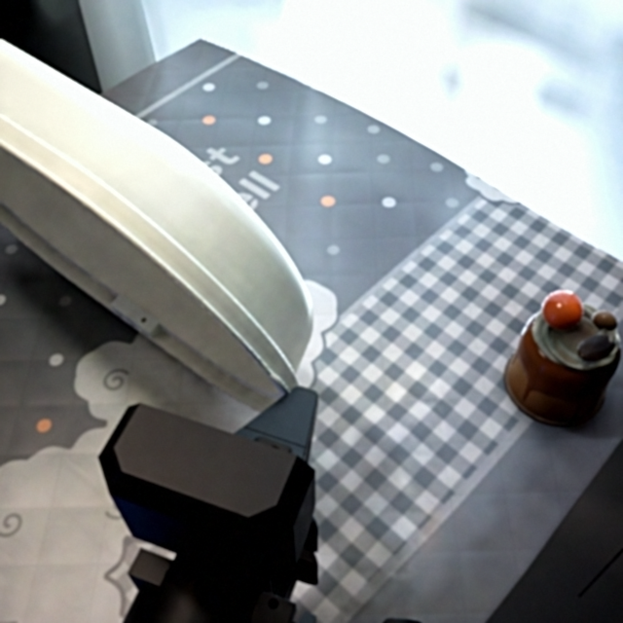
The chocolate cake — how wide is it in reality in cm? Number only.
5.4
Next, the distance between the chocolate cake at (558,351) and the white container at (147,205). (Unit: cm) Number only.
24.2
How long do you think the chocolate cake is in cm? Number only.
7.6
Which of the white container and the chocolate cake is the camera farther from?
chocolate cake
